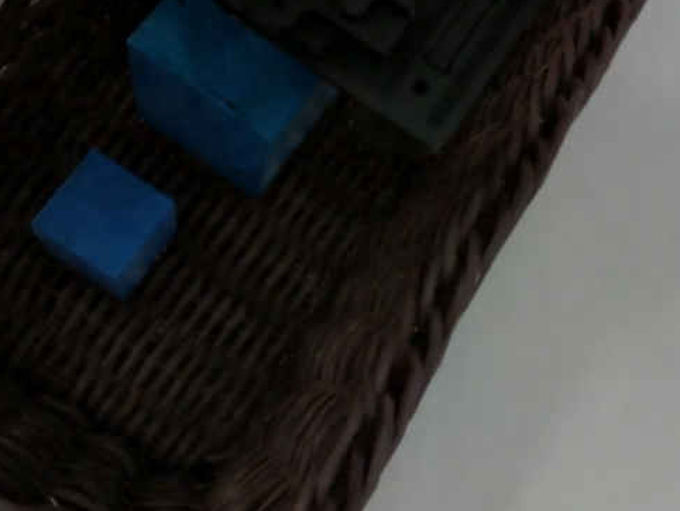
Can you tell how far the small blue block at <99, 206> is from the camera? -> 0.215 m
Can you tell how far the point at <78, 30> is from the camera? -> 0.274 m
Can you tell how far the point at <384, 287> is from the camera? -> 0.225 m
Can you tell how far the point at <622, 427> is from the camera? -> 0.275 m
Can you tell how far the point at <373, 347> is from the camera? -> 0.204 m
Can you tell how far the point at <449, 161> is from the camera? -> 0.252 m
